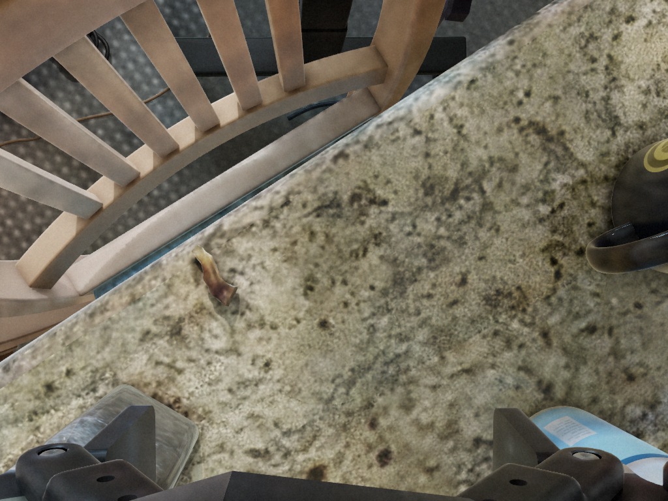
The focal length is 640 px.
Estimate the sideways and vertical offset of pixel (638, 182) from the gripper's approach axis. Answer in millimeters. 175 right, 83 up
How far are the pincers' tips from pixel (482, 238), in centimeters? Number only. 24.3
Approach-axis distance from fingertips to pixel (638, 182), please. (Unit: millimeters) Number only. 194
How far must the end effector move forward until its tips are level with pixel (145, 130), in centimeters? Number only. 36.4
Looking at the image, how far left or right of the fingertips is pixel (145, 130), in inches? 6.1 left
